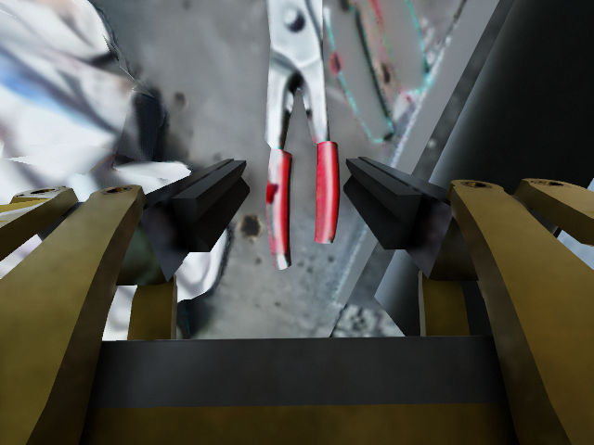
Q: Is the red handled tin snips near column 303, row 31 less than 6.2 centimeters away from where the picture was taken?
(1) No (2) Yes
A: 1
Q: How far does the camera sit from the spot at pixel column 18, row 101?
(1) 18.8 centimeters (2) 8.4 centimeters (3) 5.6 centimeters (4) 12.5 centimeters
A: 2
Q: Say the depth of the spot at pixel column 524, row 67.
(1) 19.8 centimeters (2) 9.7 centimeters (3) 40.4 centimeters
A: 2
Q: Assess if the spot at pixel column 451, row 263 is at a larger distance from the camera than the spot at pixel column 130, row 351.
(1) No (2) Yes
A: 2
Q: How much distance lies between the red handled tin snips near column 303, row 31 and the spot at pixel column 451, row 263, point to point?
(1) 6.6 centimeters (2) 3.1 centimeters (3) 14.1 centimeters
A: 3
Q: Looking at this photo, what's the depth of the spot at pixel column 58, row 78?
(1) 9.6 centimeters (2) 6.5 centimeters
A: 1
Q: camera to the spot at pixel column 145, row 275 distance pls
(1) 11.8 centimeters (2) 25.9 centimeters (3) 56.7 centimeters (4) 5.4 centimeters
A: 4
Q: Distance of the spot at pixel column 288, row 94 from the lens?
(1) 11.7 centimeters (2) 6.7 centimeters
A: 1
